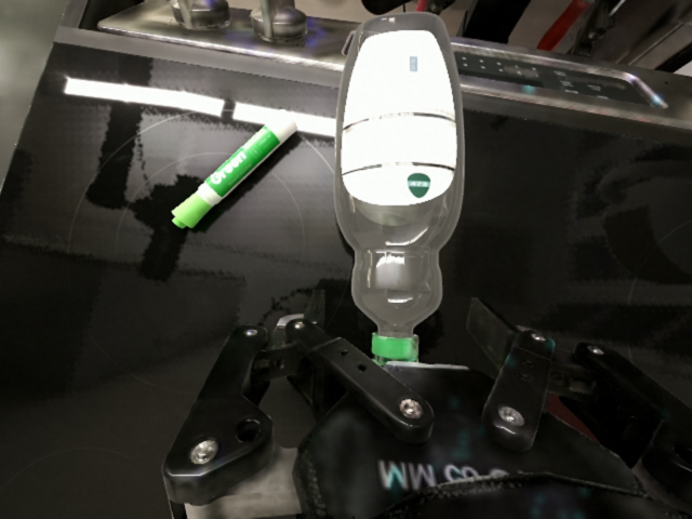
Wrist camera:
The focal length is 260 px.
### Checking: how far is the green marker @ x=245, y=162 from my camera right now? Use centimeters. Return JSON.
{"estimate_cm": 19.8}

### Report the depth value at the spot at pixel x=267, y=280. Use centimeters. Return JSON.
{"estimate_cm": 20.4}

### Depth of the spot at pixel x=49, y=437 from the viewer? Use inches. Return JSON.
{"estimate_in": 7.5}

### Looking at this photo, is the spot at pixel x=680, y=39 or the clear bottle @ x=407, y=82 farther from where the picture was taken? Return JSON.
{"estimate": "spot at pixel x=680, y=39"}

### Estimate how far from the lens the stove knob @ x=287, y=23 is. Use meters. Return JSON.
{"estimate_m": 0.226}

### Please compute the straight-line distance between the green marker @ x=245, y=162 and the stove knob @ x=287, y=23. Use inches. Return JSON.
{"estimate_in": 5.4}

